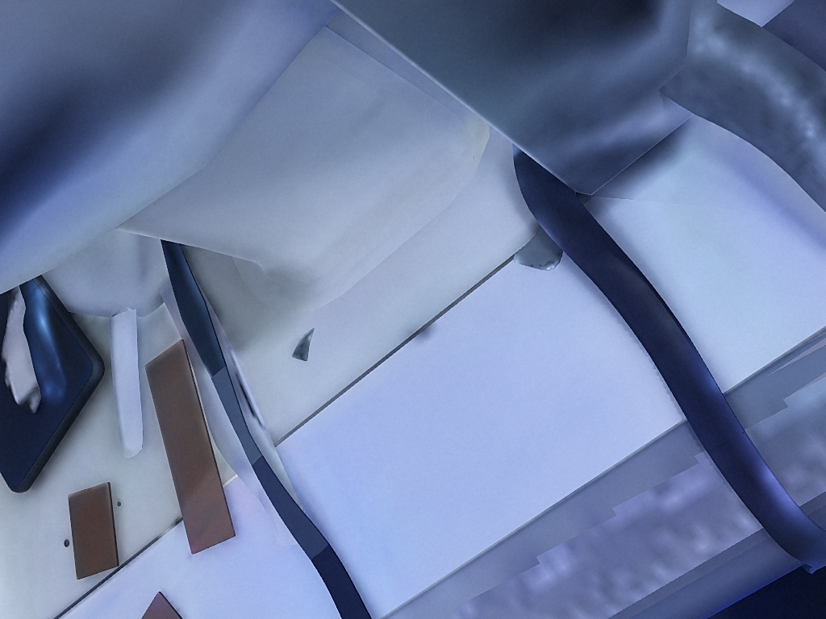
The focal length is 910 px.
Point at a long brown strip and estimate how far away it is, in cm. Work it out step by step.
Location: (200, 466)
Opposite edges: (165, 350), (213, 545)
Apparent size = sqrt((213 - 165)^2 + (545 - 350)^2) = 201 px
True size: about 8.3 cm
Depth = focal length * true size / apparent size = 910 * 8.3 / 201 = 37.6 cm
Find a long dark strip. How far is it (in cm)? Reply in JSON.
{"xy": [652, 309], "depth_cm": 27.3}
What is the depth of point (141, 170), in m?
0.244
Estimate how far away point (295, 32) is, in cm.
23.3
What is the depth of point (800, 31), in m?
0.262
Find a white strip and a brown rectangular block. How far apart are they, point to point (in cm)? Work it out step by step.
White strip: pixel (128, 411), depth: about 38.5 cm
Brown rectangular block: pixel (88, 513), depth: about 39.1 cm
Difference across the image: about 4.8 cm
Depth difference = 39.1 - 38.5 = 0.6 cm
Total distance = sqrt(difference across the image^2 + depth difference^2) = sqrt(4.8^2 + 0.6^2) = 4.8 cm
